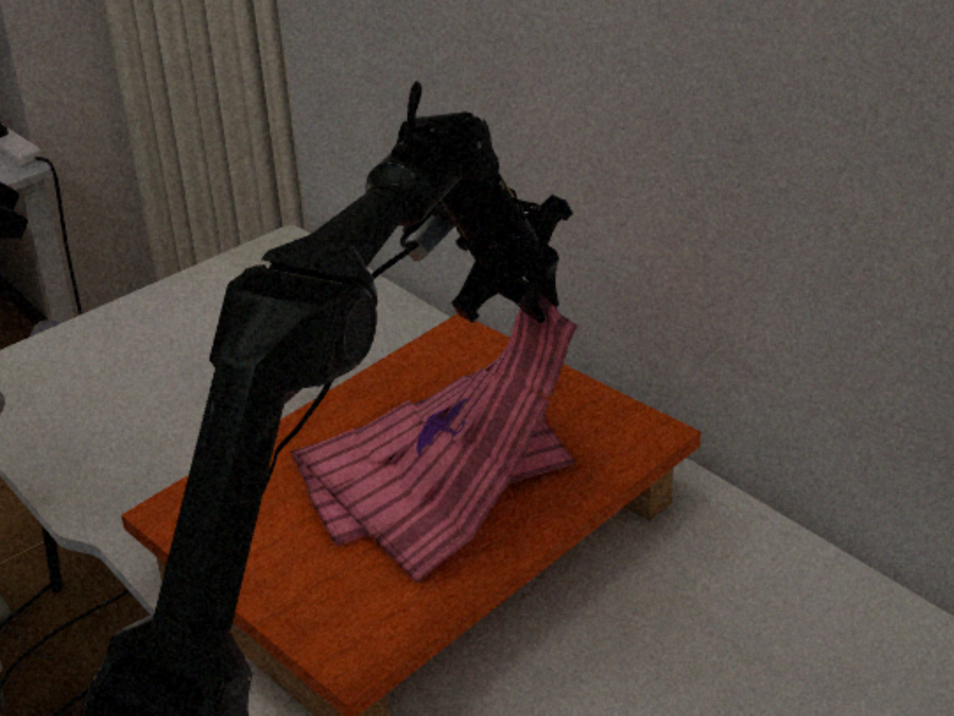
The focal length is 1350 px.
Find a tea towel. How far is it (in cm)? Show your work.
Location: (418, 477)
Edges: (328, 534), (553, 389)
Size in the image = √((553 − 328)² + (534 − 389)²) = 268 px
Physical size ≈ 27.1 cm
Depth = focal length × physical size / size in the image = 1350 × 27.1 / 268 = 136.5 cm
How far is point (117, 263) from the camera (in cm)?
312.2
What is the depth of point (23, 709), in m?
2.268
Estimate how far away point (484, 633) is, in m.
1.351
